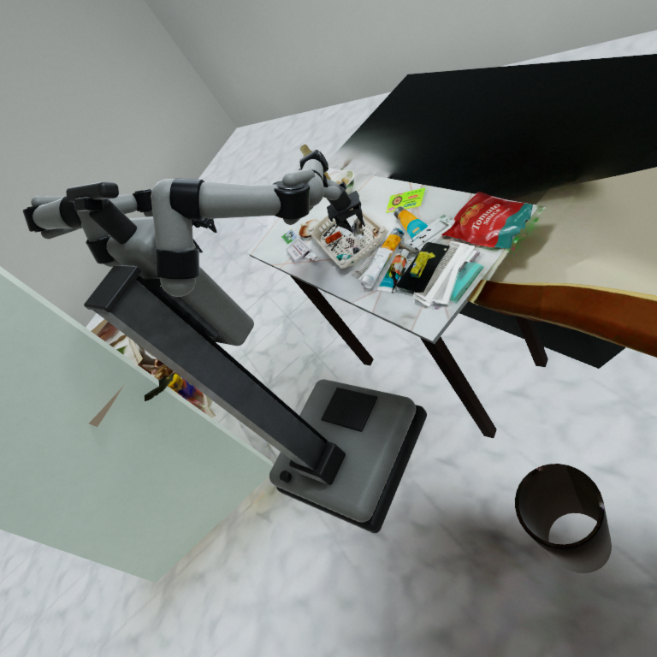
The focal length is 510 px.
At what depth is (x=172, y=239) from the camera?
3.669ft

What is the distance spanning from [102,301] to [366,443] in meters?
1.048

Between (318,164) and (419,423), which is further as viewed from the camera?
(419,423)

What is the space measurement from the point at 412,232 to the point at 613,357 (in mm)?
889

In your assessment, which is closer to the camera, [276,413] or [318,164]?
[318,164]

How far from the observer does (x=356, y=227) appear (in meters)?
1.550

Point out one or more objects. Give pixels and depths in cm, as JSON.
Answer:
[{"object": "flat teal rectangle", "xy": [459, 288], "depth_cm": 128.1}, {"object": "red tomato sauce pouch", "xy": [499, 225], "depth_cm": 132.2}, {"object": "green bindi card packet", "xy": [409, 201], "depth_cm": 159.2}, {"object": "beige plastic basket", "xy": [370, 224], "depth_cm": 162.2}]

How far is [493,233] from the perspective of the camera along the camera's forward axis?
52.04 inches

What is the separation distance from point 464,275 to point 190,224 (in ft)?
2.225

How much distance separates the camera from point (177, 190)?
109.0 cm

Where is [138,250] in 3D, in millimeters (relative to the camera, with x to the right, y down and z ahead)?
(-438, -180, 1179)

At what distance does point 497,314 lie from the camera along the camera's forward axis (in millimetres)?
1987

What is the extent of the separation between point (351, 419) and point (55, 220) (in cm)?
117.4

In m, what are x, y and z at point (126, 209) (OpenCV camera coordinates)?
(-0.605, -0.357, 1.533)

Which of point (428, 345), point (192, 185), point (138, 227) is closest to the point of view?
point (192, 185)

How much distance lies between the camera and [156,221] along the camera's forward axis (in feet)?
3.657

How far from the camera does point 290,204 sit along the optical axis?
44.13 inches

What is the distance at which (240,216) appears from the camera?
1132mm
